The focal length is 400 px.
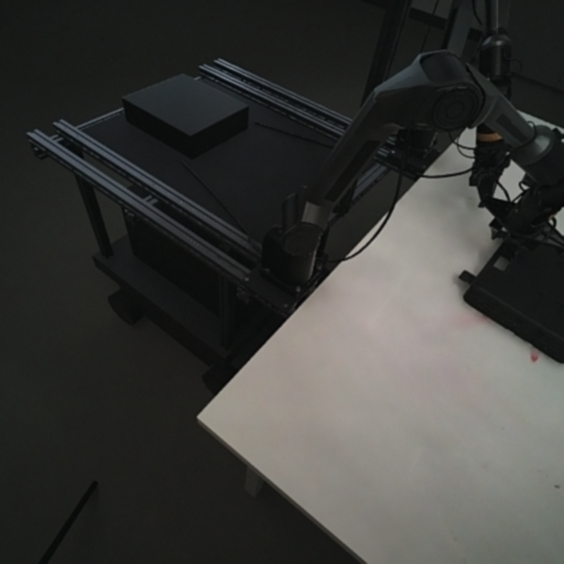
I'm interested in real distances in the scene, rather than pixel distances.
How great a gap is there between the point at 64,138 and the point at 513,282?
1.13 m

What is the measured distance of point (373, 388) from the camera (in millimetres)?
681

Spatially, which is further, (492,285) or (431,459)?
(492,285)

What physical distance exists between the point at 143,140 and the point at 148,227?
27.5 centimetres

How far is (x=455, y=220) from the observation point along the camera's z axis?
38.32 inches

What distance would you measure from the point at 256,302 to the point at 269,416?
69.8 centimetres

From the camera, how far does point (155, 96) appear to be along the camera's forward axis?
3.651ft

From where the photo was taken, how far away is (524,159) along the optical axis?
1.821 feet

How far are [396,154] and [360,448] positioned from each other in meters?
0.80

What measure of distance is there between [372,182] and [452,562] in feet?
2.82

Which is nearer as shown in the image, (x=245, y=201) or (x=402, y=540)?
(x=402, y=540)

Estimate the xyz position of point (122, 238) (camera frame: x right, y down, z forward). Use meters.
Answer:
(-0.596, -0.163, 1.513)

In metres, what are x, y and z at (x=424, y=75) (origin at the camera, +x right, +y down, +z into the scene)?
(0.169, -0.245, 0.479)

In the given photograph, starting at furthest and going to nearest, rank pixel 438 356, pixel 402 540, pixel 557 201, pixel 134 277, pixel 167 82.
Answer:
pixel 134 277, pixel 167 82, pixel 438 356, pixel 557 201, pixel 402 540

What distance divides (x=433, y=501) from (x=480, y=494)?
7.6 centimetres

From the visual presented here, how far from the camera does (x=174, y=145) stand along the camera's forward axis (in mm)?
1070

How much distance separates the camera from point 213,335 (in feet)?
4.23

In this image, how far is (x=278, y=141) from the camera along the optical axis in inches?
45.75

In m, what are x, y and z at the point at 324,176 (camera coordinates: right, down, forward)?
(0.062, -0.153, 0.587)

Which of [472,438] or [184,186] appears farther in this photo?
[184,186]

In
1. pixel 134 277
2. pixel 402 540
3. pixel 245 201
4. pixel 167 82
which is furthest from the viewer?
pixel 134 277

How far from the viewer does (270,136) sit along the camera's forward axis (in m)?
1.18

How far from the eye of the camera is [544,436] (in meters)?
0.66
